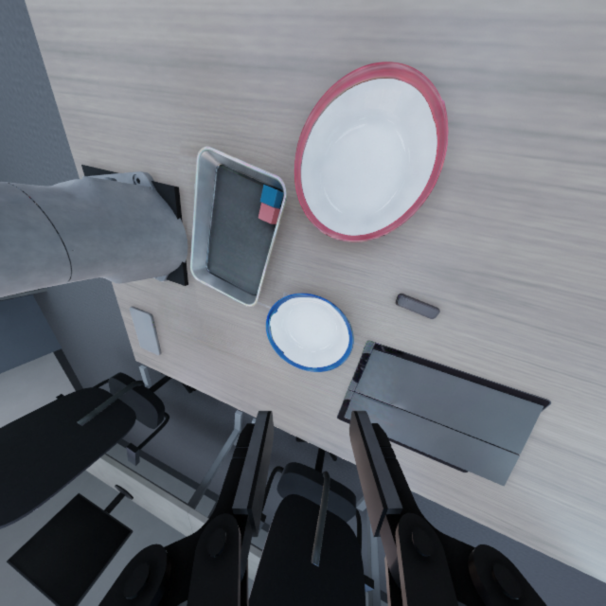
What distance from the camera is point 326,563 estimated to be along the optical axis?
78.2 cm

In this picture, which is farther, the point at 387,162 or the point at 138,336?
the point at 138,336

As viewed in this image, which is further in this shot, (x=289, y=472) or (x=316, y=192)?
(x=289, y=472)

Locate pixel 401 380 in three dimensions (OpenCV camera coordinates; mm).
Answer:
(166, 129, 295)

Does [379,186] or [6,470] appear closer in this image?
[379,186]

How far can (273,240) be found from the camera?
0.242m

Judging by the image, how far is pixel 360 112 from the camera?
17.9cm

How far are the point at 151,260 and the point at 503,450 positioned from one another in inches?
25.71

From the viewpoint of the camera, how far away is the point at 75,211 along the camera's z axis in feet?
0.660

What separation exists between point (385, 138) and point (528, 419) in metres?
0.430

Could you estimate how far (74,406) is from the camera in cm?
107.8

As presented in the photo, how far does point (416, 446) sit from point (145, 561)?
0.446 metres

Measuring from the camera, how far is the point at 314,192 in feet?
0.708

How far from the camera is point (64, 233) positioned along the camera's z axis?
19.2 centimetres

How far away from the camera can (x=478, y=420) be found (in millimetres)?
283

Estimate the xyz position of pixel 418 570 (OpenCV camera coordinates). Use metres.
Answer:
(0.031, 0.073, 0.048)

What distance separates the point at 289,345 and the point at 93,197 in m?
0.332

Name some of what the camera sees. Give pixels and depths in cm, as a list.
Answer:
- blue block (268,194): 22.5 cm
- grey tray (208,158): 23.4 cm
- grey rectangular slab (147,337): 46.7 cm
- white dish (307,318): 30.3 cm
